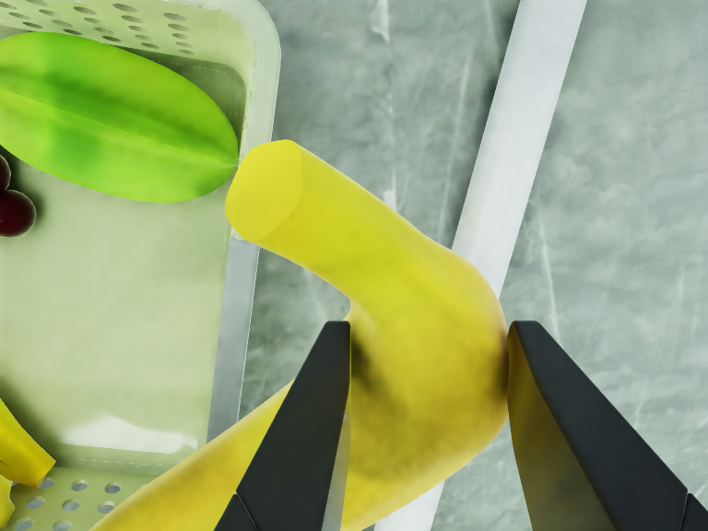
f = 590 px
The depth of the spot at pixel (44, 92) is one hundred ninety-six millimetres.
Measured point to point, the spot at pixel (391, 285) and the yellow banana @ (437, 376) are twenty-three millimetres apart.
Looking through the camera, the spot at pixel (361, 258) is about sixty-eight millimetres away.
